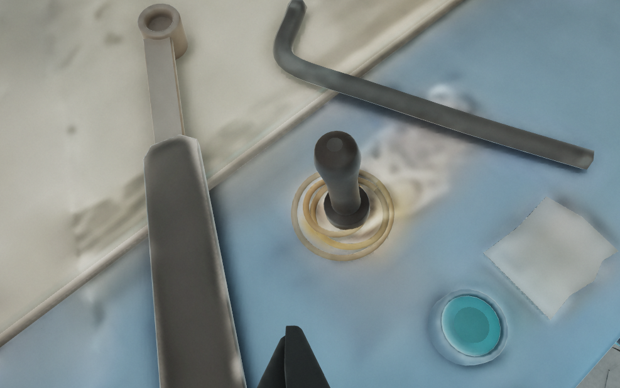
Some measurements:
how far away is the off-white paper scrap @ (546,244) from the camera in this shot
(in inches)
8.8 inches

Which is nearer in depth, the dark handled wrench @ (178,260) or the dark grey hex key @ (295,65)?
the dark handled wrench

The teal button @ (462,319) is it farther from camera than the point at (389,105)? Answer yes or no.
no

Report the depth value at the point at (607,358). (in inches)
27.3 inches

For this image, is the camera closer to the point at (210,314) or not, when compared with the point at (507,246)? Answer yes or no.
yes

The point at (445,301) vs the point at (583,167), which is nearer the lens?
the point at (445,301)

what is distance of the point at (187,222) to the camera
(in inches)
8.0 inches

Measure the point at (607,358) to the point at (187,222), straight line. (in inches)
27.6 inches

